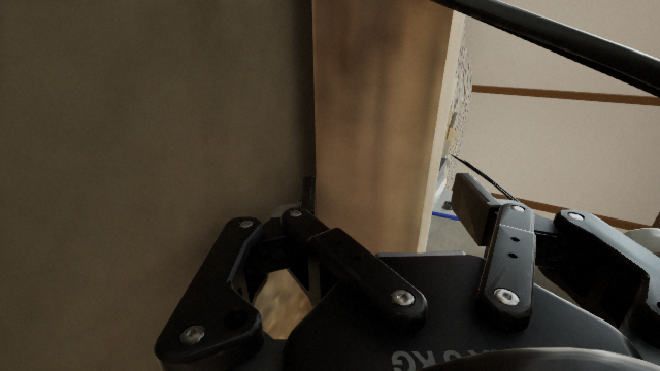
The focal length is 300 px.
Give me the depth of pixel (322,195). (Unit: inches)
Close to 6 in.
Give me the depth of pixel (634,267). (Unit: inches)
Close to 3 in.
Give me the depth of pixel (416,291). (Unit: inches)
Close to 3 in.
Give me the depth of pixel (294,237). (Unit: inches)
Close to 4 in.
Give me the depth of pixel (444,308). (Unit: inches)
Close to 3 in.
